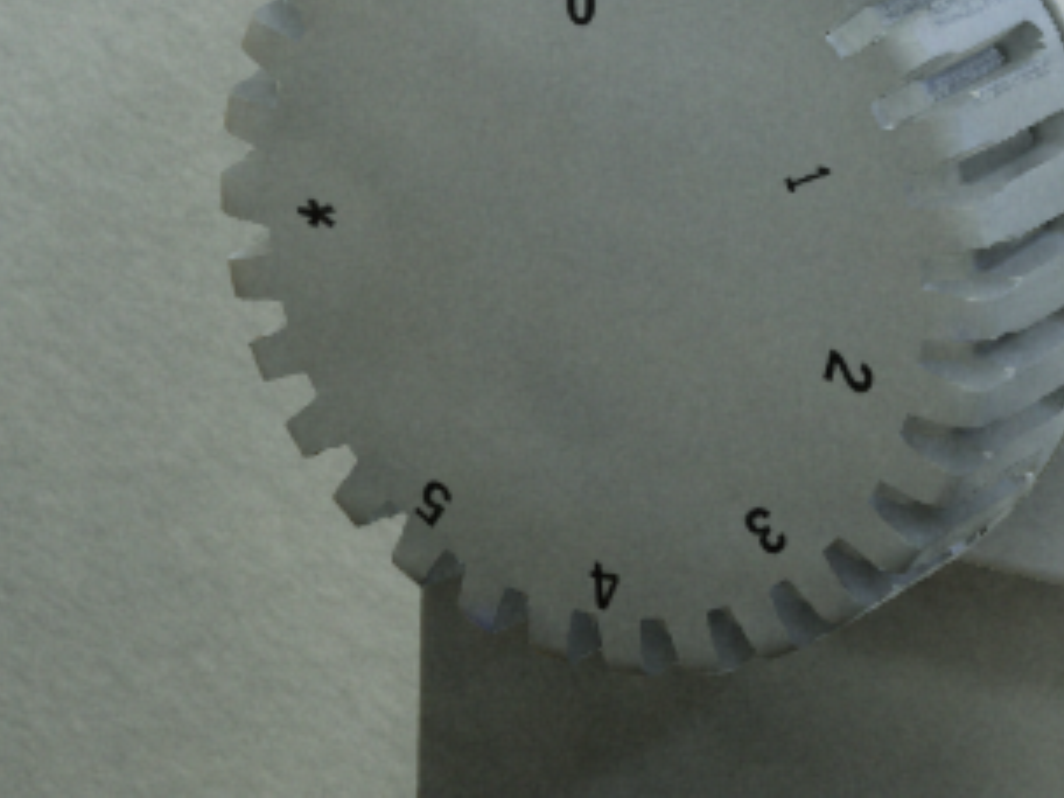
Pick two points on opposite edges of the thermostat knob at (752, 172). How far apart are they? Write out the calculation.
Real size ≈ 5.7 cm
Edges: (315, 391), (1053, 22)
Apparent size = √((1053 - 315)² + (391 - 22)²) = 825 px
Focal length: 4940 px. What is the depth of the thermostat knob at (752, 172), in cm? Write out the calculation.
Depth = focal length · real size / apparent size = 4940 · 5.7 / 825 = 34.1 cm
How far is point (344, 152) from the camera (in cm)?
33.2
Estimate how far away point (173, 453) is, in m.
0.56
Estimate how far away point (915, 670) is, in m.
0.37
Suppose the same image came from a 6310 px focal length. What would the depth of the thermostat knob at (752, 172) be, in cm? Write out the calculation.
Depth = focal length · real size / apparent size = 6310 · 5.7 / 825 = 43.6 cm
